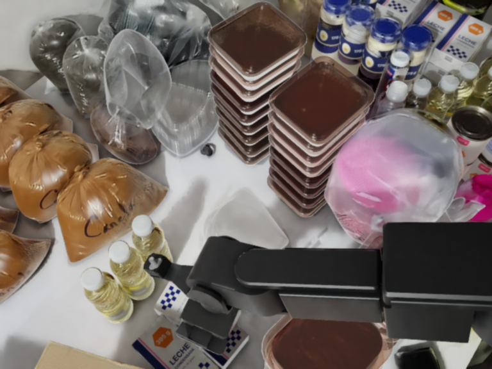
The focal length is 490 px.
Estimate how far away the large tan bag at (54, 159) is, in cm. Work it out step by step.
True span ≈ 15.7 cm
Edge pixels: (18, 207), (74, 133)
Apparent span = √((74 - 18)² + (207 - 133)²) = 93 px
Depth = focal length × true span / apparent span = 490 × 15.7 / 93 = 82.7 cm
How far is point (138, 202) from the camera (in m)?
0.841
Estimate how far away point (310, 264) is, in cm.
50.1
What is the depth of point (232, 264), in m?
0.540
